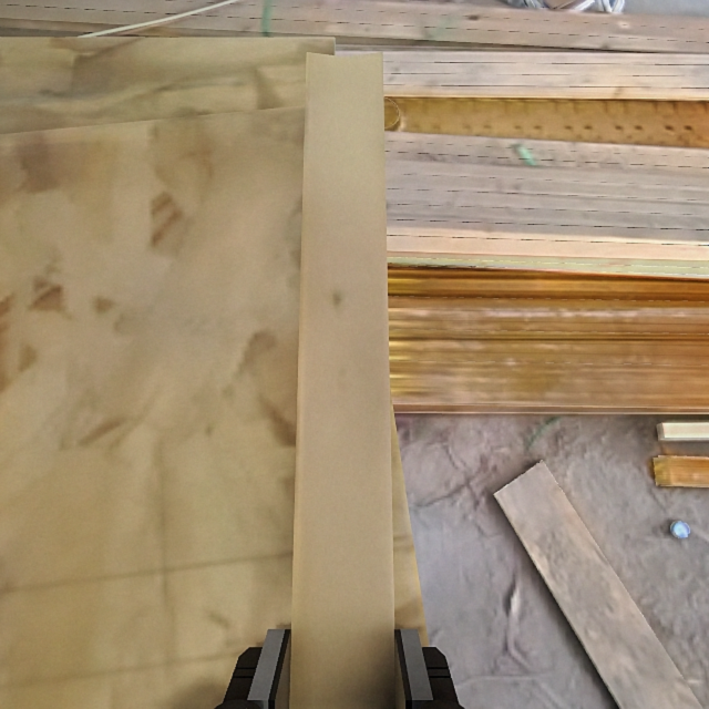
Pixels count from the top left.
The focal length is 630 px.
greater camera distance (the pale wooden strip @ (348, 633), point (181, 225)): point (181, 225)
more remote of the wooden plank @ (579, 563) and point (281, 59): wooden plank @ (579, 563)
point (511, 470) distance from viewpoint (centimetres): 105.6
